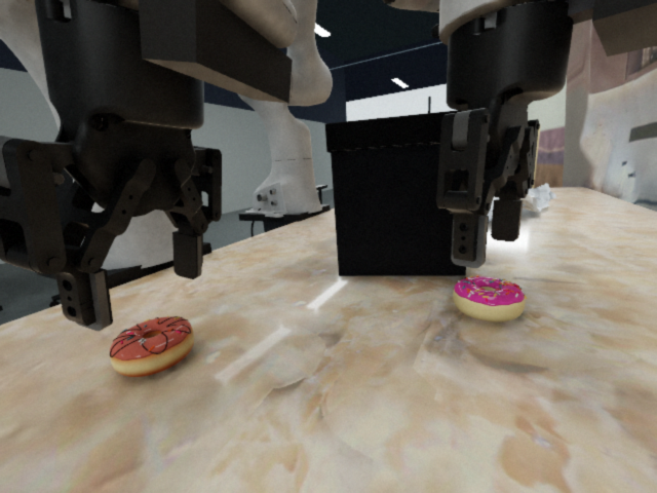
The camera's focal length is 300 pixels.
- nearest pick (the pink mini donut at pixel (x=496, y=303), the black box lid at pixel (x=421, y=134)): pink mini donut
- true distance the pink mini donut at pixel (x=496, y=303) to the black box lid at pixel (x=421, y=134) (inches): 6.9
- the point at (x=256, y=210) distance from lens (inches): 33.6
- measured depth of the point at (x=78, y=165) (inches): 5.8
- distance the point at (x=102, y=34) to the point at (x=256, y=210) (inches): 28.7
